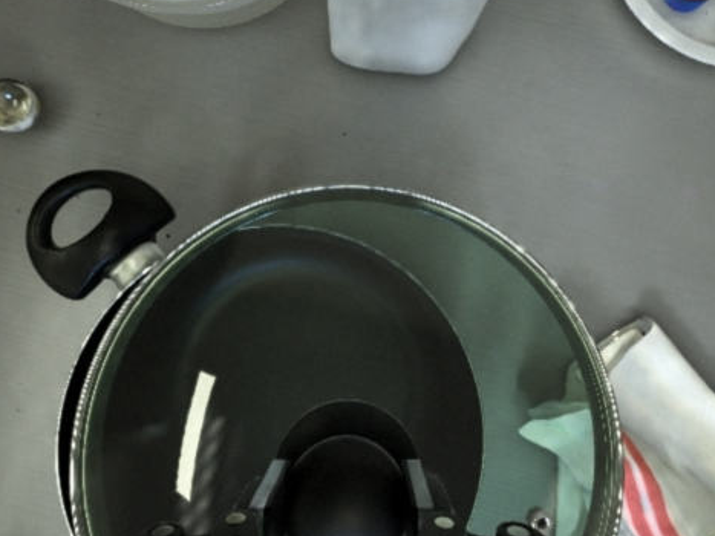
[INFO] the serving utensil at (13,107) depth value (cm): 34.7
[INFO] closest to lens, point (62,293) or point (224,35): point (62,293)
[INFO] point (626,492) camera depth (cm): 29.3
[INFO] point (616,141) distance to camera (cm): 35.6
[INFO] the serving utensil at (13,107) ↔ point (616,141) distance (cm): 52.1
[INFO] point (689,251) camera range (cm): 35.6
[INFO] sensor-to-point (170,84) distance (cm): 35.3
[INFO] depth to point (605,126) (cm): 35.6
